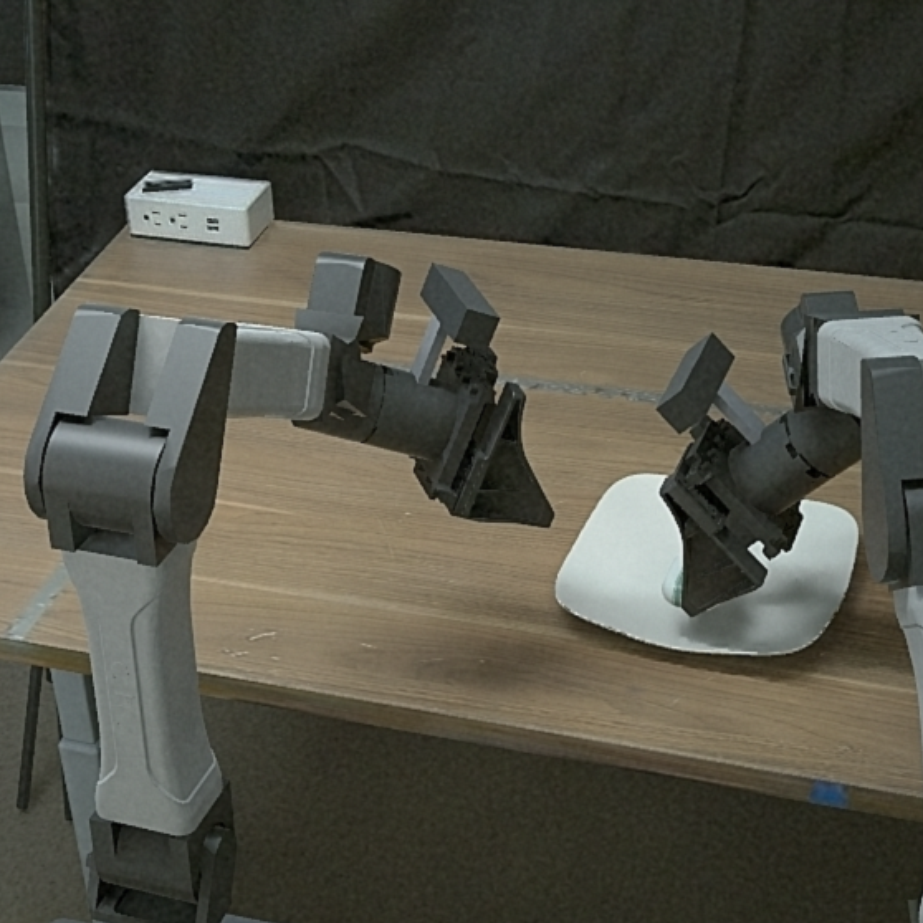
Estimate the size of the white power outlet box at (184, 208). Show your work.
Physical size ≈ 16.0 cm
Edge pixels: (124, 202), (274, 217)
Apparent size = √((274 - 124)² + (217 - 202)²) = 151 px
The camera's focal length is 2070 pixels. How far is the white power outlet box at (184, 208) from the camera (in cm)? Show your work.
Depth = focal length · physical size / apparent size = 2070 · 16.0 / 151 = 219.3 cm
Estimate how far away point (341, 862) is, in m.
2.64
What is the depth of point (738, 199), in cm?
204.7
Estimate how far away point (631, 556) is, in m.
1.65
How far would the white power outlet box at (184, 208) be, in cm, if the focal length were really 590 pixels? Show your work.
Depth = focal length · physical size / apparent size = 590 · 16.0 / 151 = 62.5 cm
